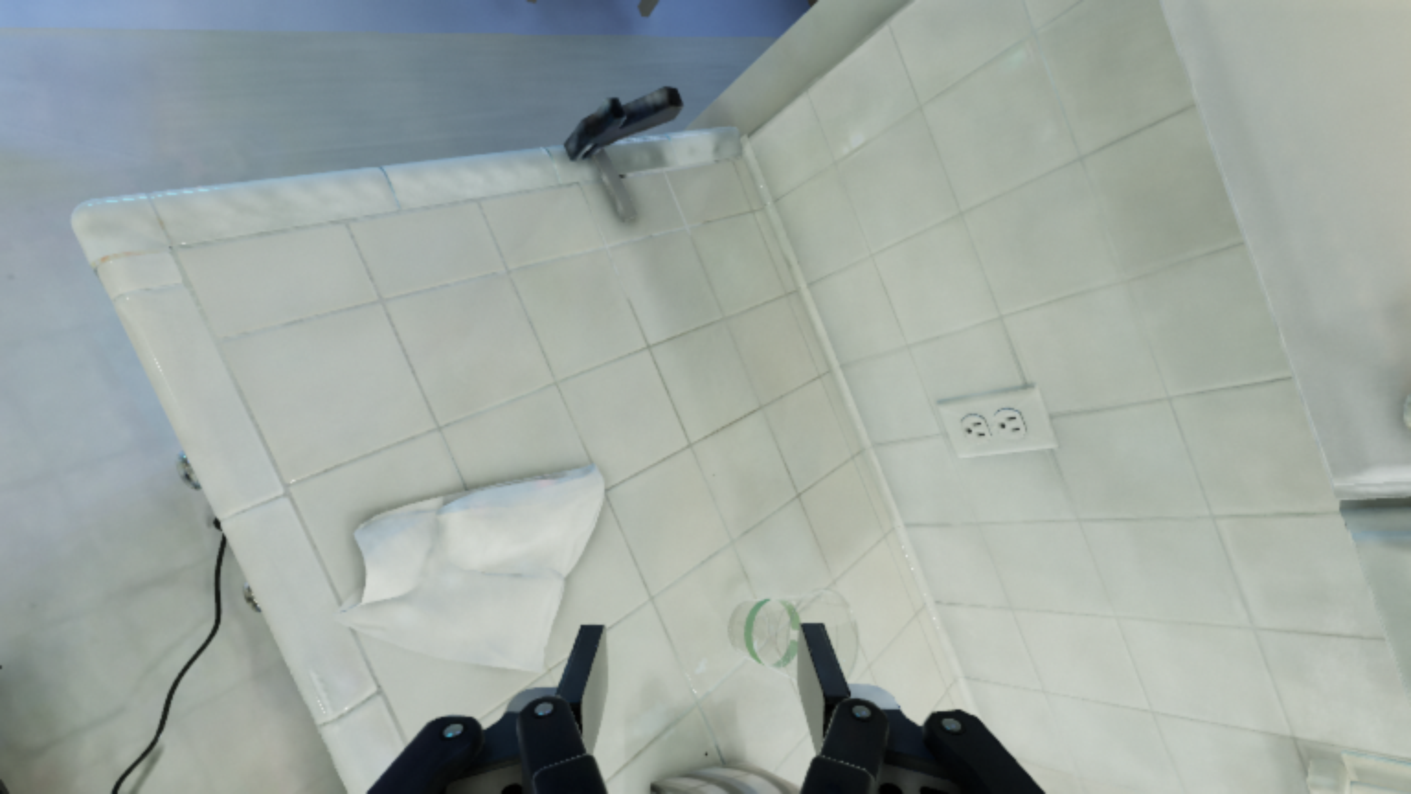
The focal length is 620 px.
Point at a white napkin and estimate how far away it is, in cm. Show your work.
Pixel: (502, 600)
Edge pixels: (367, 521), (567, 574)
Span in the image = sqrt((567 - 367)^2 + (574 - 521)^2) = 207 px
Physical span: about 16.4 cm
Distance from the camera = focal length * physical span / span in the image = 620 * 16.4 / 207 = 49.1 cm
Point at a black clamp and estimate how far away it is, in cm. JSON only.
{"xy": [610, 129], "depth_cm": 58.4}
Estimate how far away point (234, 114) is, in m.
1.26
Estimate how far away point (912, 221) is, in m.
0.66
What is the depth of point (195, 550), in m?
1.10
